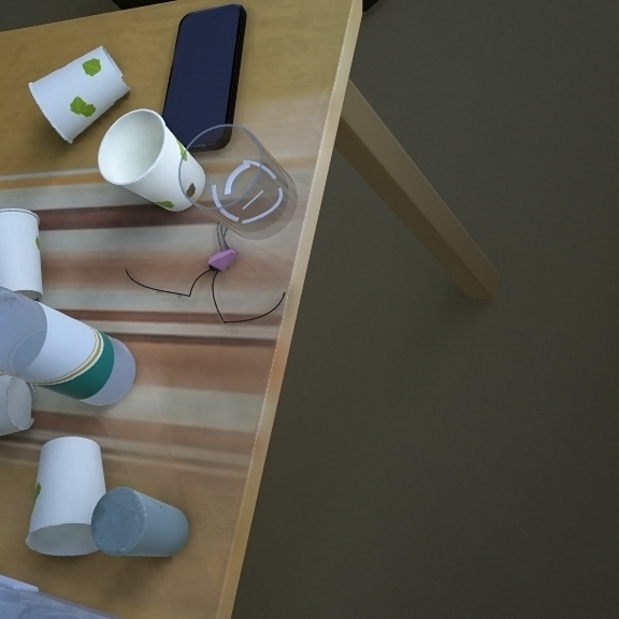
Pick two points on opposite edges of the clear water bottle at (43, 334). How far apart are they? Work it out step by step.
Physical span: about 6.3 cm
Edge pixels: (24, 381), (55, 309)
Span in pixels = sqrt((55 - 24)^2 + (381 - 309)^2) = 78 px
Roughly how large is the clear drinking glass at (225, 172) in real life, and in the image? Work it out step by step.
Physical span: about 10.7 cm
Edge pixels: (192, 139), (282, 229)
Span in pixels = sqrt((282 - 192)^2 + (229 - 139)^2) = 127 px
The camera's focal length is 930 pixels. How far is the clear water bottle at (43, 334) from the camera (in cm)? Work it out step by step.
Depth = focal length * physical span / span in pixels = 930 * 6.3 / 78 = 75.1 cm
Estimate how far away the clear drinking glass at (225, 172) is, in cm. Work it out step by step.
Depth = focal length * physical span / span in pixels = 930 * 10.7 / 127 = 78.4 cm
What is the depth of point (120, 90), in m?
0.936
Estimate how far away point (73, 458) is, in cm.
78.2
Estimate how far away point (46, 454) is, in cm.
79.3
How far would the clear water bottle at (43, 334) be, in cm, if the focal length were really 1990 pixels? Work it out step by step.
Depth = focal length * physical span / span in pixels = 1990 * 6.3 / 78 = 160.7 cm
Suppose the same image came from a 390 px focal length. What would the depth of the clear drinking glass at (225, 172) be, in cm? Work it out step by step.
Depth = focal length * physical span / span in pixels = 390 * 10.7 / 127 = 32.9 cm
